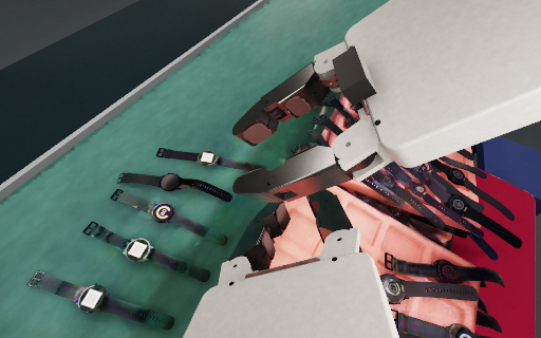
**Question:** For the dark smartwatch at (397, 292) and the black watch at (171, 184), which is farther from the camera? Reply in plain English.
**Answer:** Given the dark smartwatch at (397, 292) and the black watch at (171, 184), the farther one from the lens is the black watch.

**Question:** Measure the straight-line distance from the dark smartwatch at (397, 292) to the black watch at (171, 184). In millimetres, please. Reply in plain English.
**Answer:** The dark smartwatch at (397, 292) and the black watch at (171, 184) are 461mm apart.

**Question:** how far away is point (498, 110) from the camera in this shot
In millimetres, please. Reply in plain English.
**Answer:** Along the camera's viewing axis, point (498, 110) is 176mm out.

